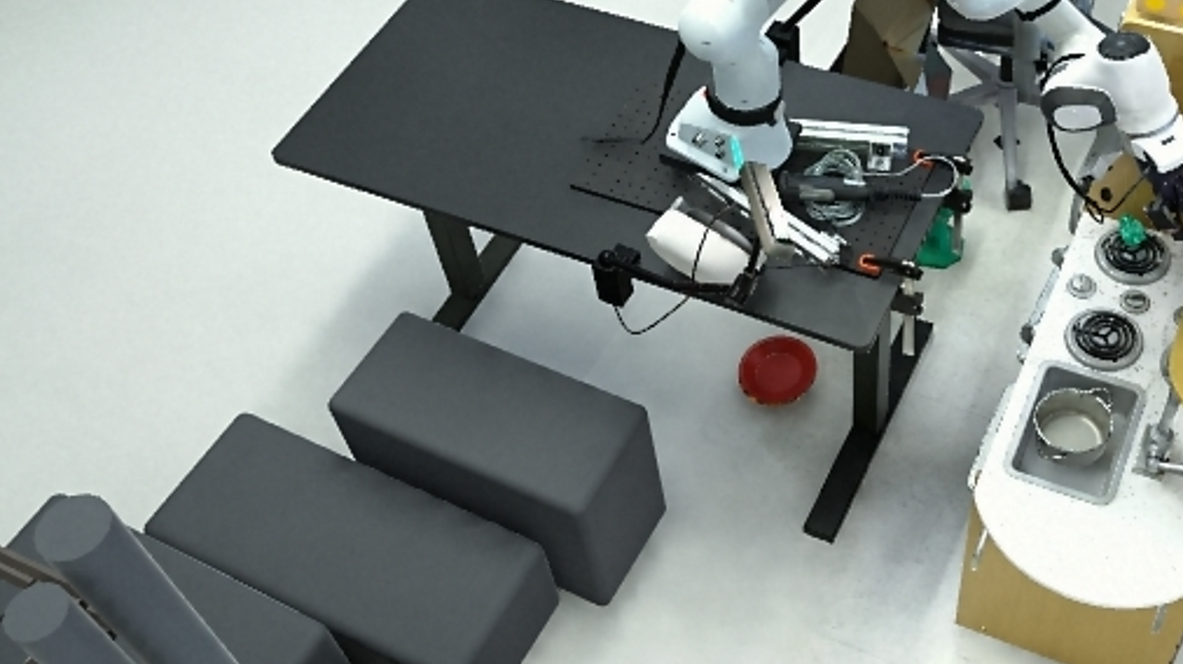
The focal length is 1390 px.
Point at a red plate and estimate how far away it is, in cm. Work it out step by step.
Location: (786, 365)
Endpoints: (751, 394), (803, 342)
Size in the image = √((803 − 751)² + (394 − 342)²) = 74 px
Physical size ≈ 16.9 cm
Depth = focal length × physical size ÷ size in the image = 1390 × 16.9 ÷ 74 = 317.4 cm
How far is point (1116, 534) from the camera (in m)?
2.188
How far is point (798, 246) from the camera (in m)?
2.356
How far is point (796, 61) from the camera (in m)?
2.747
